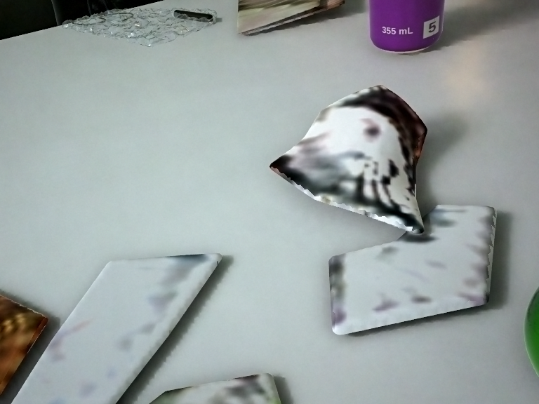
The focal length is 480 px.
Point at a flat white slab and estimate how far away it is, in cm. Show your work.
Pixel: (446, 264)
Edge pixels: (330, 283), (493, 247)
Size in the image = √((493 − 330)² + (283 − 247)²) = 167 px
Physical size ≈ 8.6 cm
Distance = focal length × physical size / size in the image = 480 × 8.6 / 167 = 24.7 cm
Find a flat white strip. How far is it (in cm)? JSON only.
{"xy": [138, 311], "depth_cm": 25.6}
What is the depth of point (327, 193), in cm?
28.4
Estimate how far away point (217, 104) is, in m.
0.425
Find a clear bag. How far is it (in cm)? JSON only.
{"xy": [138, 29], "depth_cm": 57.8}
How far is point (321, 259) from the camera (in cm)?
27.0
